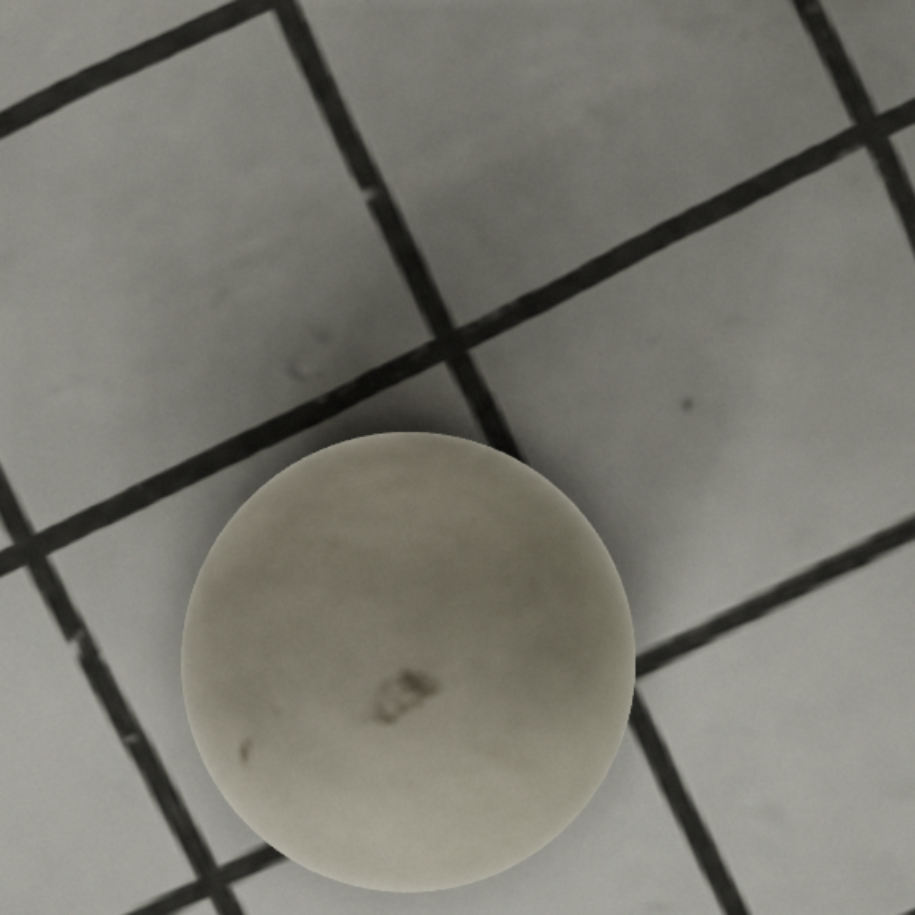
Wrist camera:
<question>Along the gripper's pointing direction, how far is the fingertip plane from the point at (841, 688)?</question>
<answer>5.5 cm</answer>
<question>To aim straight at the point at (251, 628), how far up or down in the gripper frame should the gripper travel?</question>
<answer>up: 0.3 cm</answer>
<question>Is the tool tip left of the point at (841, 688)? Reply YES or NO.</question>
<answer>YES</answer>
